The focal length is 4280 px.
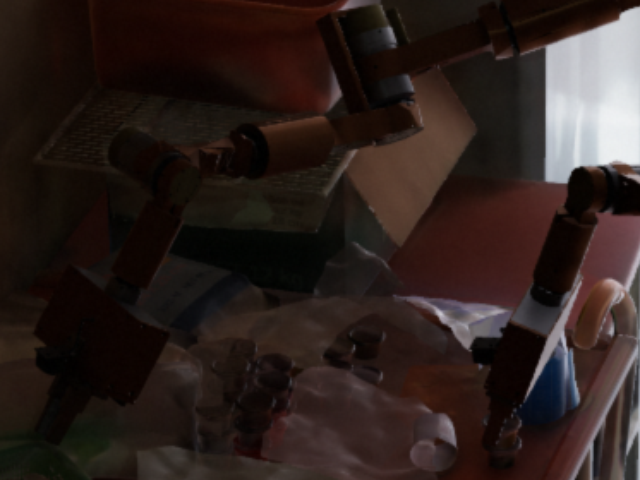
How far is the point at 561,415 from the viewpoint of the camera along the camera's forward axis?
14.884 ft

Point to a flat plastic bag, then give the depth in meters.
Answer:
[321, 438], 4.432 meters

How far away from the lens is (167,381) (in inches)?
173.46

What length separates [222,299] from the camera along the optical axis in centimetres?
469.9

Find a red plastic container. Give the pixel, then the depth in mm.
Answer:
[170, 6], 4780 mm

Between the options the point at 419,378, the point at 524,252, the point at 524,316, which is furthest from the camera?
the point at 524,252

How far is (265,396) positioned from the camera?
4.430m

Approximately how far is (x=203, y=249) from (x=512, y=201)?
1.464ft

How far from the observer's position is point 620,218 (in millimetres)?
5027

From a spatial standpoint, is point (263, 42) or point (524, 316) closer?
point (524, 316)

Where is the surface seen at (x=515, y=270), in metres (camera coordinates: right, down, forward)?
(0.224, 0.034, 4.904)

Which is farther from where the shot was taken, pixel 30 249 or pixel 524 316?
pixel 30 249

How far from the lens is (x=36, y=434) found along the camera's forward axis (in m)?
4.395

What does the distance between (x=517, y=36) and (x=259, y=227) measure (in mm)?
418

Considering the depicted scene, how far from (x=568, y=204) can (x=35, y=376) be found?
1.938 feet

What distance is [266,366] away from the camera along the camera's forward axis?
4.495 m

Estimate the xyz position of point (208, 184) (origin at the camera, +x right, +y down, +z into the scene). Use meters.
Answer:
(-0.121, -0.061, 4.663)

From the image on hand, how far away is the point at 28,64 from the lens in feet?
15.739

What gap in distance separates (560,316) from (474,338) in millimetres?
316
